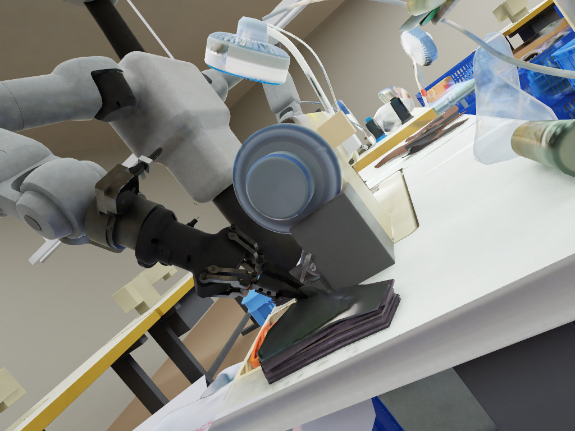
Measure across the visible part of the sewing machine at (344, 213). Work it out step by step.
Physical size ≈ 22.3 cm
Endpoints: (261, 128), (393, 264)
Apparent size = √((393 − 261)² + (264 − 128)²) = 190 px
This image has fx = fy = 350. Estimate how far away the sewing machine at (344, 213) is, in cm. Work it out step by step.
Depth = focal length × physical size ÷ apparent size = 350 × 22.3 ÷ 190 = 41.1 cm
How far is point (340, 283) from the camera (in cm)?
43.7
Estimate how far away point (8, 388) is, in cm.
150.8
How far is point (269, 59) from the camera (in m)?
0.64
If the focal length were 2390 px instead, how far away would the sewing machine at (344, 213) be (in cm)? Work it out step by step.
Depth = focal length × physical size ÷ apparent size = 2390 × 22.3 ÷ 190 = 280.5 cm
